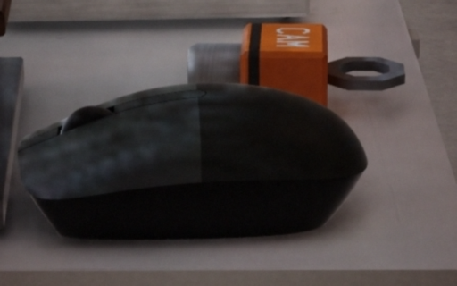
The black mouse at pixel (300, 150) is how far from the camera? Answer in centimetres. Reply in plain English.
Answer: Measured from the camera, the black mouse at pixel (300, 150) is 57 cm away.
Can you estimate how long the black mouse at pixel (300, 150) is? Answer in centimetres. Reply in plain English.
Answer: At full length, the black mouse at pixel (300, 150) measures close to 11 cm.
